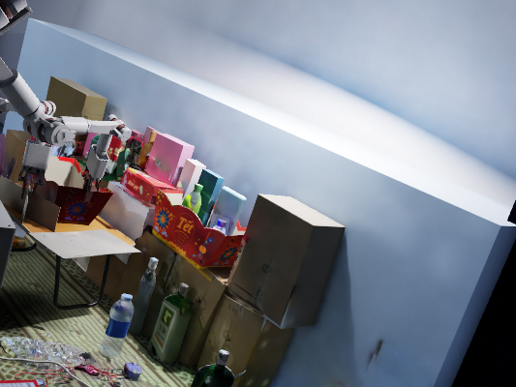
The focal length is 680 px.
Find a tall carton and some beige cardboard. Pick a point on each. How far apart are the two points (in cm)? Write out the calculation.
Tall carton: at (305, 257), depth ≈ 202.7 cm
Beige cardboard: at (12, 193), depth ≈ 245.7 cm
Gap in the image plane ≈ 100.1 cm
Depth gap = 245.7 − 202.7 = 43.0 cm
Total distance = √(gap in the image plane² + depth gap²) = √(100.1² + 43.0²) = 108.9 cm
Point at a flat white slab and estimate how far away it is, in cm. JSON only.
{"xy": [106, 245], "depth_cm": 237.3}
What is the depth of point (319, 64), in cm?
278.8
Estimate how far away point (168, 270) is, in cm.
239.2
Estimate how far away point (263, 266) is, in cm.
213.6
